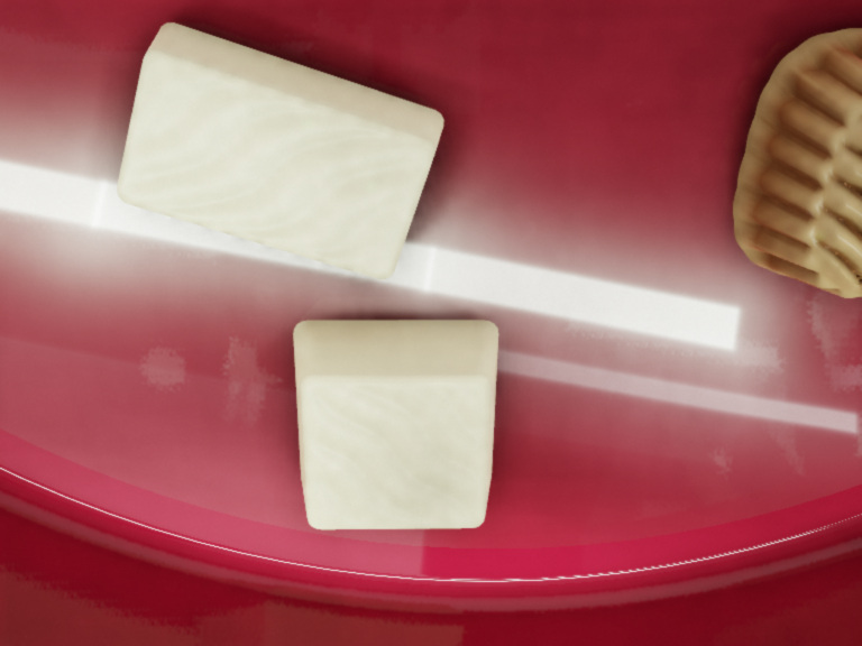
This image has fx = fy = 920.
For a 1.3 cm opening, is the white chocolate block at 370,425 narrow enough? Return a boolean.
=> False
